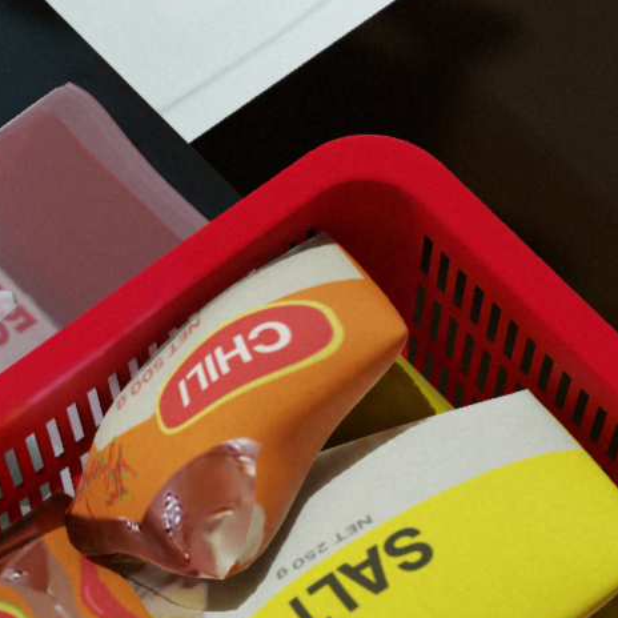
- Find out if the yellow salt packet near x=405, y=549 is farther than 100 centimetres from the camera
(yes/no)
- No
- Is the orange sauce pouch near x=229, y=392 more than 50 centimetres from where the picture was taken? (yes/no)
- Yes
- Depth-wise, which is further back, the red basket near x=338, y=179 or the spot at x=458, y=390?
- The spot at x=458, y=390
